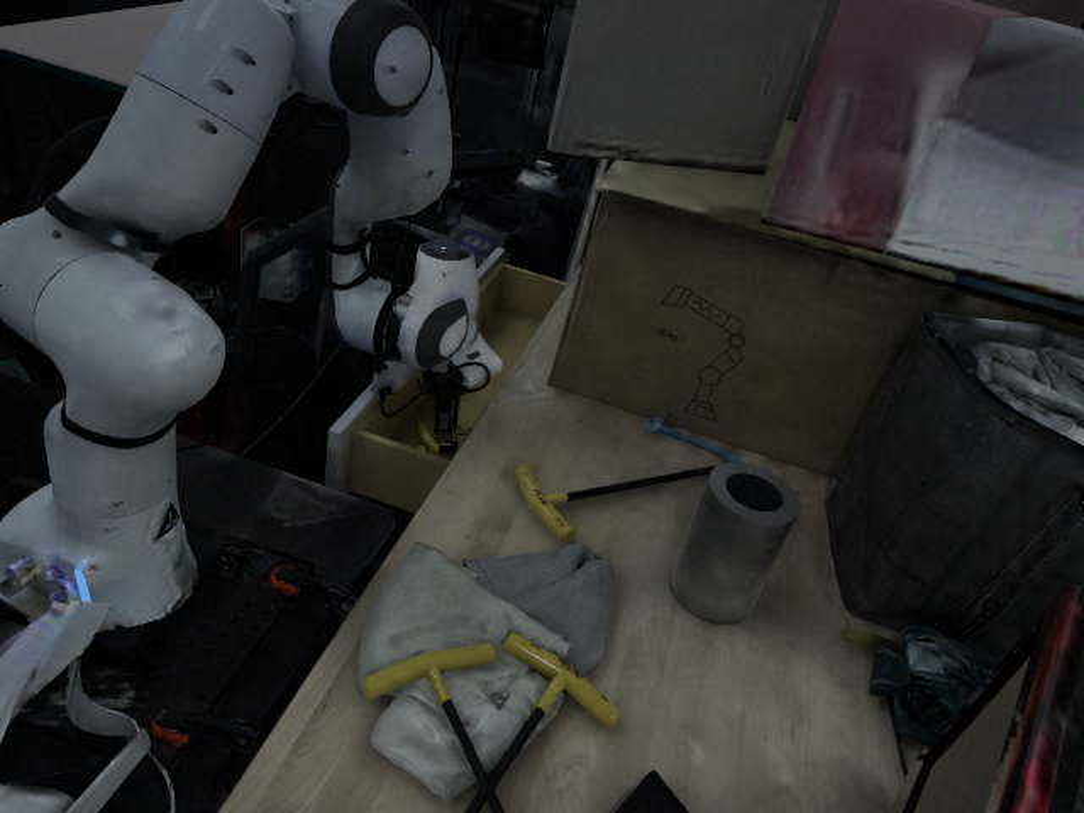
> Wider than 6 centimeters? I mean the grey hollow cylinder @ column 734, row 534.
Yes
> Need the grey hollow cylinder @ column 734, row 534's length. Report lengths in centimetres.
Roughly 18.1 centimeters
